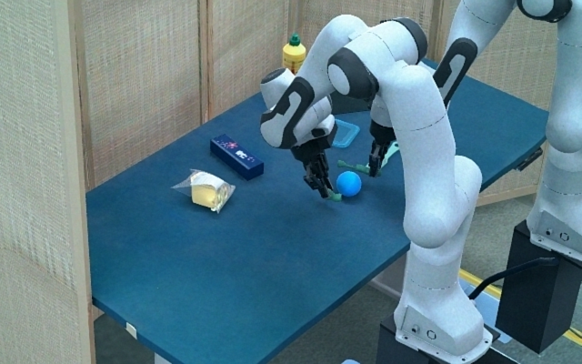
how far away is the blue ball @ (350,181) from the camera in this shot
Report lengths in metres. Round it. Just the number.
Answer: 3.0
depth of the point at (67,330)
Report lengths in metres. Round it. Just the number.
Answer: 2.9
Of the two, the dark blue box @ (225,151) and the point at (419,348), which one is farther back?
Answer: dark blue box @ (225,151)
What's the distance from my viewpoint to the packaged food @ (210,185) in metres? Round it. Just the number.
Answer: 3.0
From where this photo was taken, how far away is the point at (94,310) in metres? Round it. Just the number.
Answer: 3.7
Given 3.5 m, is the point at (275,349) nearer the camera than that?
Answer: yes
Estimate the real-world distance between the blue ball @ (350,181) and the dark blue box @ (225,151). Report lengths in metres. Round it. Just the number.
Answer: 0.3
